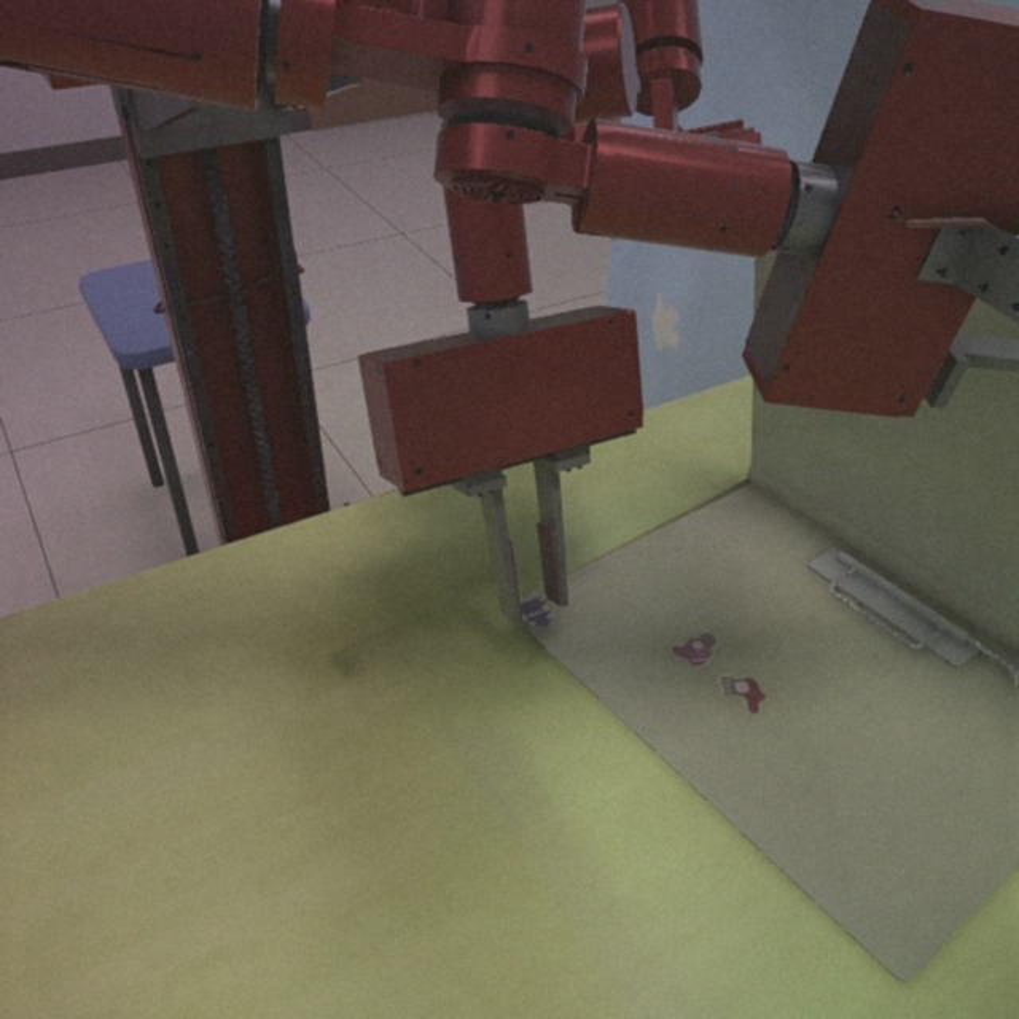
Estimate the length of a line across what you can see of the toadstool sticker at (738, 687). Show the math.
Physical span: about 3.1 cm
Endpoints: (718, 675), (760, 701)
Span in pixels = sqrt((760 - 718)^2 + (701 - 675)^2) = 49 px
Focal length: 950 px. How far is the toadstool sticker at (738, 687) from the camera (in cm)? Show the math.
Depth = focal length * physical span / span in pixels = 950 * 3.1 / 49 = 60.1 cm
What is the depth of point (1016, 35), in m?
0.33
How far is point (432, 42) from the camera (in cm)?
34.1
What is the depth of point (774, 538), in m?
0.71
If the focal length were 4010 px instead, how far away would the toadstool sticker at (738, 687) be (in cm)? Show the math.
Depth = focal length * physical span / span in pixels = 4010 * 3.1 / 49 = 253.7 cm
